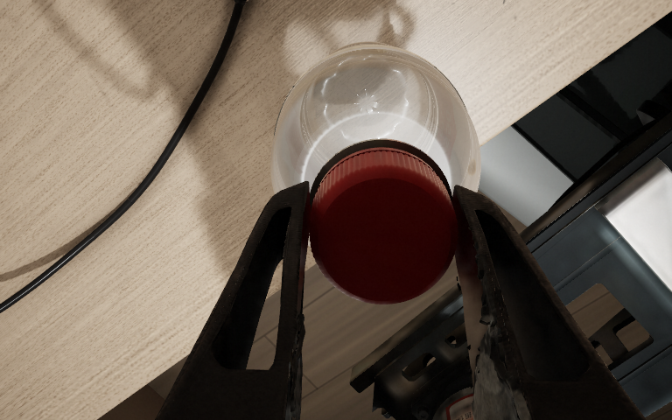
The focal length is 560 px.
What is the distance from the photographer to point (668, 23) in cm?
76.3

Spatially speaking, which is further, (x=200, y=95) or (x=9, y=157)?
(x=9, y=157)

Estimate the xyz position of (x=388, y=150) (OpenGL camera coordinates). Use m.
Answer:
(0.011, 0.013, -0.119)

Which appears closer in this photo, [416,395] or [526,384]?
[526,384]

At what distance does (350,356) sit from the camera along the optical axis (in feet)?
4.29

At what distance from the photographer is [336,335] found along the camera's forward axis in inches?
50.64

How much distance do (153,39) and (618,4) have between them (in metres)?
0.26

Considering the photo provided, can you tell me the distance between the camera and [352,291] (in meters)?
0.12

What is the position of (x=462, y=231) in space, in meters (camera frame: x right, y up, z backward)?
(0.025, -0.004, -0.110)

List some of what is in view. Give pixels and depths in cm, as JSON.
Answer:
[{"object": "black cable", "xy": [119, 210], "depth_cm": 35.5}]

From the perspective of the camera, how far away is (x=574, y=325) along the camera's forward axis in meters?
0.08

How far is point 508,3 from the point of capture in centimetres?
31.5

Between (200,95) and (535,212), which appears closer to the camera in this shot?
(200,95)

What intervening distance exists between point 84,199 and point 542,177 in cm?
70.6

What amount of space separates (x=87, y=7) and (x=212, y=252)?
0.537ft

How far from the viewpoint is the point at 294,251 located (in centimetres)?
9.7

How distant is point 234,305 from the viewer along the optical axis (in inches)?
3.43

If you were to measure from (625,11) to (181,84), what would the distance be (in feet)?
0.84
